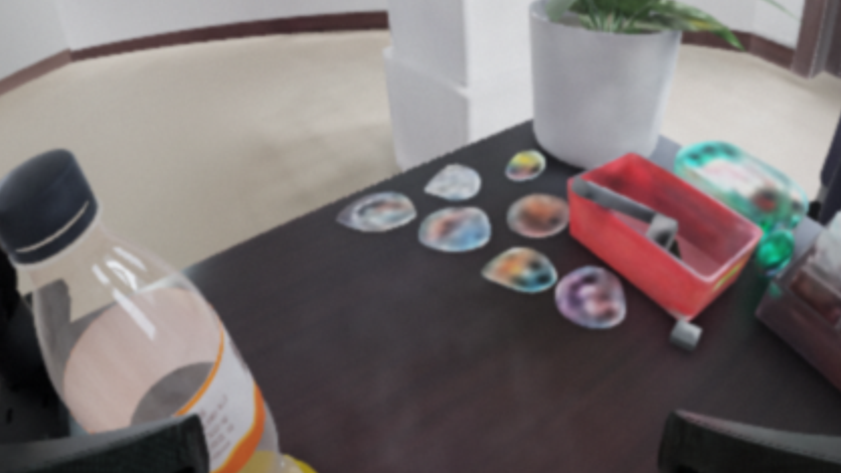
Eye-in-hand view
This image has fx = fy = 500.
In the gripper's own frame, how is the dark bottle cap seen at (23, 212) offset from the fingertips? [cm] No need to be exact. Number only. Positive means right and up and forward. (-9, 5, 1)
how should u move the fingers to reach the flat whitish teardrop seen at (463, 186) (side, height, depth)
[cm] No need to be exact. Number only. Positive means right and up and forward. (4, 1, 40)
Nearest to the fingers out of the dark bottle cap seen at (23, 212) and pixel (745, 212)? dark bottle cap seen at (23, 212)
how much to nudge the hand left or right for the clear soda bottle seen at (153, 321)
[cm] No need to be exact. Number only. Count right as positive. -7
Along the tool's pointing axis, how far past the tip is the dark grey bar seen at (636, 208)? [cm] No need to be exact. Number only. 28
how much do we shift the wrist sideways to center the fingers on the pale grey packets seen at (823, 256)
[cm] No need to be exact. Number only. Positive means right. 29
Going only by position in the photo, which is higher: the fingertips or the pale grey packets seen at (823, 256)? the pale grey packets seen at (823, 256)
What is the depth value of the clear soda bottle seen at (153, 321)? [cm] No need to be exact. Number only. 12
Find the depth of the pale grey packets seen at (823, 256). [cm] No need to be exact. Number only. 28
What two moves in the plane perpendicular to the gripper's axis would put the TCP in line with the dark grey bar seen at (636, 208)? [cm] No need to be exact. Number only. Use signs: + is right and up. (17, 1)
